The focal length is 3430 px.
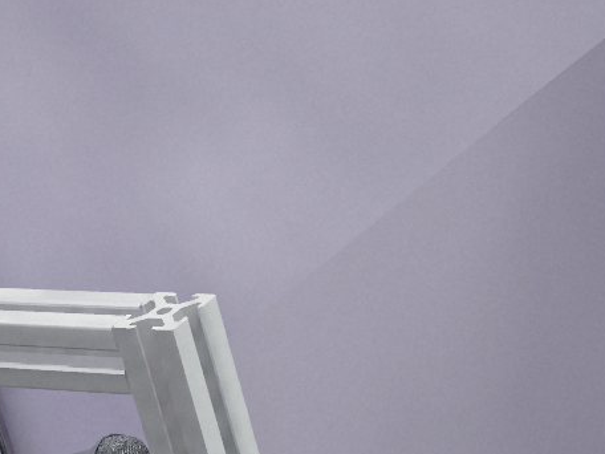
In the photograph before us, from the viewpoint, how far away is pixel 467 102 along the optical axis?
298.3 centimetres

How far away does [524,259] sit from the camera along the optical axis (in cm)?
200.9

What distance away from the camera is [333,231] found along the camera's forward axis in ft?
10.28

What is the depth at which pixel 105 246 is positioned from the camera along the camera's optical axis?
3.30m

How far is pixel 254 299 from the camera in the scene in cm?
322.6

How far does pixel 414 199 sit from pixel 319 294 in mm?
104

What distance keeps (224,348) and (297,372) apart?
83 millimetres

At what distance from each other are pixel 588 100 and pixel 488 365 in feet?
0.62

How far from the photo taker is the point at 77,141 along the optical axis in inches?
128.37

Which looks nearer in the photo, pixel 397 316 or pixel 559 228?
pixel 397 316

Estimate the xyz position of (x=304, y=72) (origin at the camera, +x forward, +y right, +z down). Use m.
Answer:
(3.068, 0.002, -0.138)

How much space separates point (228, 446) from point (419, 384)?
7.17 inches

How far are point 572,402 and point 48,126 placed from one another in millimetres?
1298

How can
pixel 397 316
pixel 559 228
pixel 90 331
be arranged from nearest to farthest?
pixel 90 331, pixel 397 316, pixel 559 228

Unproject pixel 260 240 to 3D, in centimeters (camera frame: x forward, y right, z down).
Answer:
(318.8, -3.9, 1.3)

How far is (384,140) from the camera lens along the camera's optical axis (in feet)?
10.02

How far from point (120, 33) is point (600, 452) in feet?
3.88

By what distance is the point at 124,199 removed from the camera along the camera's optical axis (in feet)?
10.70

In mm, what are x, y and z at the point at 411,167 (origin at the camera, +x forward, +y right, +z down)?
(3049, 97, -52)

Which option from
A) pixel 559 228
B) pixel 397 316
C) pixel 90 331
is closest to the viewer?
pixel 90 331

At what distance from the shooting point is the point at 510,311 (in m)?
2.00

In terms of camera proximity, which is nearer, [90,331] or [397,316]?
[90,331]
